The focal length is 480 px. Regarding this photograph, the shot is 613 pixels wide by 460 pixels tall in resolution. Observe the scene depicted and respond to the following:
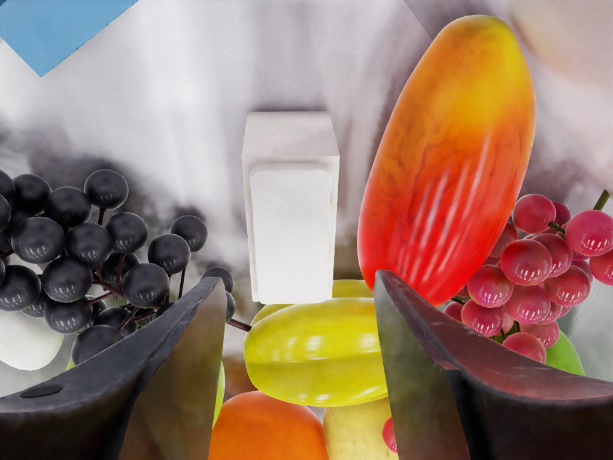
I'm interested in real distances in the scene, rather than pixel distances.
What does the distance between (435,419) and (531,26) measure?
112 mm

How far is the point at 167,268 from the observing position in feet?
0.597

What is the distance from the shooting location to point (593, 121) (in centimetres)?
14.3

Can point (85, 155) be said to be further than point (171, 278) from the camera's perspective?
No

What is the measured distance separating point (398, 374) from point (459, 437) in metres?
0.042

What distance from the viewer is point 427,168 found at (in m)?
0.151

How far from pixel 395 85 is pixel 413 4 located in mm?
28

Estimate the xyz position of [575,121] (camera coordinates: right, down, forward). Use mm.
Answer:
(89, -36, 157)

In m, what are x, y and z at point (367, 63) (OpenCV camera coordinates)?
(0.022, -0.061, 0.175)

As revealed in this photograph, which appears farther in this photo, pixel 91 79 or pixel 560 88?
pixel 91 79

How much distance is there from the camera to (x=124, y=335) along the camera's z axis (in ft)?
0.586

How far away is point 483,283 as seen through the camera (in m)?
0.177

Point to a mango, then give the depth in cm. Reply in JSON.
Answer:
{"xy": [455, 103], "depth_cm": 14.1}

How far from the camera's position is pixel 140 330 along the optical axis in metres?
0.100

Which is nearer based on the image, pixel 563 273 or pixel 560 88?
pixel 560 88

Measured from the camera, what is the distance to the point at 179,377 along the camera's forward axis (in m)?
0.096

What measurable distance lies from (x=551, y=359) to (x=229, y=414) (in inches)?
6.04

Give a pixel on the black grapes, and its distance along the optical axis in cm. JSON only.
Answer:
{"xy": [29, 224], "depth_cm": 15.8}

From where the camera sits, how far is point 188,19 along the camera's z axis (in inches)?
6.42
